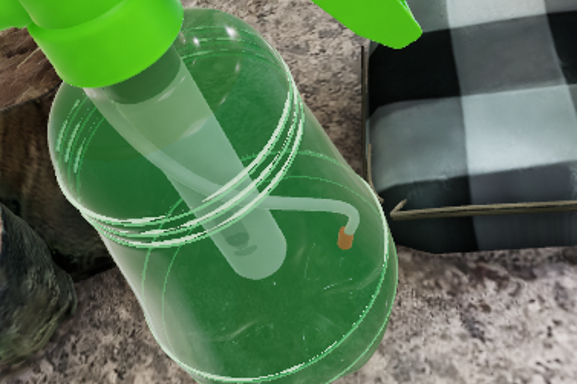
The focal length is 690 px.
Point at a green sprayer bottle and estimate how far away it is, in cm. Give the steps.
Position in the image: (222, 265)
Opposite edges: (125, 279), (336, 146)
Apparent size = √((336 - 125)² + (279 - 146)²) = 249 px
Physical size ≈ 9.0 cm
Depth = focal length × physical size / apparent size = 690 × 9.0 / 249 = 24.9 cm
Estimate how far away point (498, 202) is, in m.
0.311
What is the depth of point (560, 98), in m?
0.325
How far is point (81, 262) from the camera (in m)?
0.389
